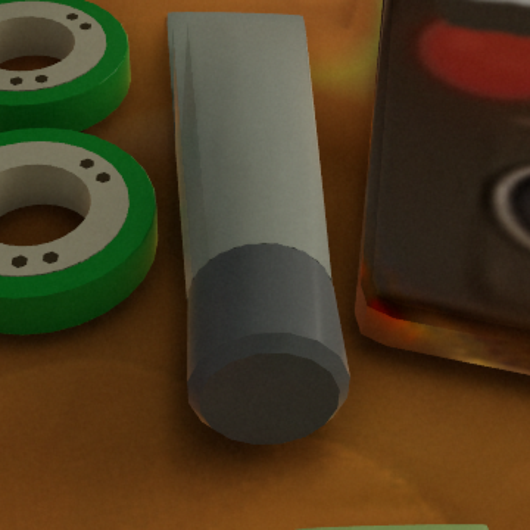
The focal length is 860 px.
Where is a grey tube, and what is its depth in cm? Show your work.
Location: (231, 99)
Edge pixels: (176, 157), (317, 146)
Apparent span = √((317 − 176)² + (157 − 146)²) = 141 px
Physical span ≈ 3.2 cm
Depth = focal length × physical span / apparent span = 860 × 3.2 / 141 = 19.5 cm
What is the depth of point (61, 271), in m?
0.169
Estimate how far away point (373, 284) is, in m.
0.170
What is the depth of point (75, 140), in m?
0.196
